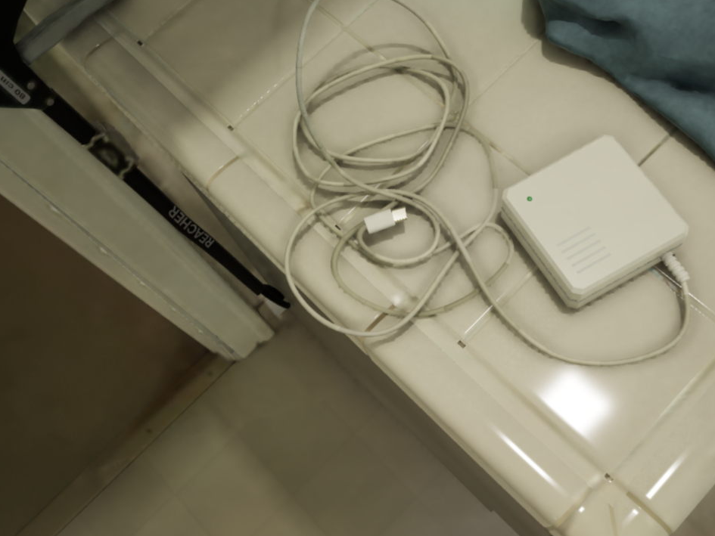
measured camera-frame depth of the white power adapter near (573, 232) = 45.0 centimetres
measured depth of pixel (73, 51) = 59.6 centimetres
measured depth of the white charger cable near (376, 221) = 48.3 centimetres
